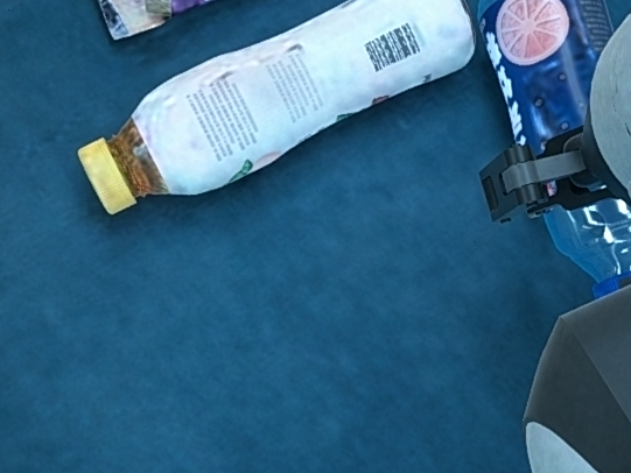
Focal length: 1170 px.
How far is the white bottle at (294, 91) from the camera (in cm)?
63.0
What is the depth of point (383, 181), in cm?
66.2
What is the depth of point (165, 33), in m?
0.695
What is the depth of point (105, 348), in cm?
62.8
